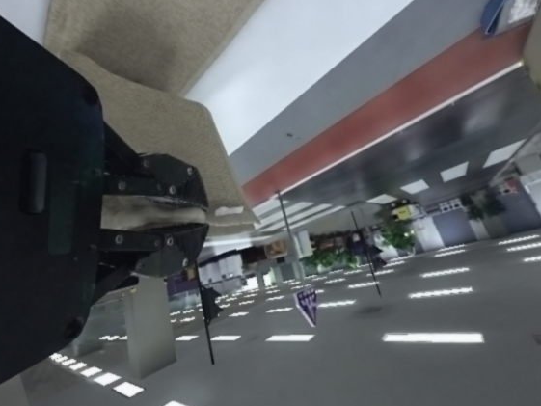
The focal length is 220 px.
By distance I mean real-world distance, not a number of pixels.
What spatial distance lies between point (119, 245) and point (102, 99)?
0.186 meters

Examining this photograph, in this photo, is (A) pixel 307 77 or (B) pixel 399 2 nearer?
(B) pixel 399 2

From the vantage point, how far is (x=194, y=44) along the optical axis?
0.310 meters

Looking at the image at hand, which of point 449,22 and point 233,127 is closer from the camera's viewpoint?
point 233,127

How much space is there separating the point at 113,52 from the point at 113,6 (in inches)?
2.34

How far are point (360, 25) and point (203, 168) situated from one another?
0.338 m

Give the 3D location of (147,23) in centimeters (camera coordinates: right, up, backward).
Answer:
(-14.7, 21.4, -27.7)

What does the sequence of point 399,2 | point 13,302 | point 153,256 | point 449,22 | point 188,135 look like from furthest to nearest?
point 449,22 > point 399,2 > point 188,135 > point 153,256 > point 13,302

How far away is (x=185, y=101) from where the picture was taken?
11.82 inches

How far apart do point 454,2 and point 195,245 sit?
1.880m

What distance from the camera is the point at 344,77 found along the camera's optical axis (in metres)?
1.531

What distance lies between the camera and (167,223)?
0.196m

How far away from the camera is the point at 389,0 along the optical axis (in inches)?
12.78

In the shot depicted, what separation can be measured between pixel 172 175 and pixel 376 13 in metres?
0.407

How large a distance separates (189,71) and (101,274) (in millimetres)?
344

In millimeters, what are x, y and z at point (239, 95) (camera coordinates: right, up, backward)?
(-58, 203, -427)

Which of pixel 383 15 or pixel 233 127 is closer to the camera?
pixel 383 15

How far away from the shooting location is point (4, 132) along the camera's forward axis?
0.051 meters

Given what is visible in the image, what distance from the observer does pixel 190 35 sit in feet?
0.980

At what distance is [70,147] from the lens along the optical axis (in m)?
0.064

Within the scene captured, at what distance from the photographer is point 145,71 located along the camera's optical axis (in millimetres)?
334

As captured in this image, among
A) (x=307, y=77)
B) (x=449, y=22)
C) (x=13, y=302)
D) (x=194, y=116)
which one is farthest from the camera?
(x=449, y=22)

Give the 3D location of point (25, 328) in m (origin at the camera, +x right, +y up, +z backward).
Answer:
(-0.058, -0.030, -0.053)
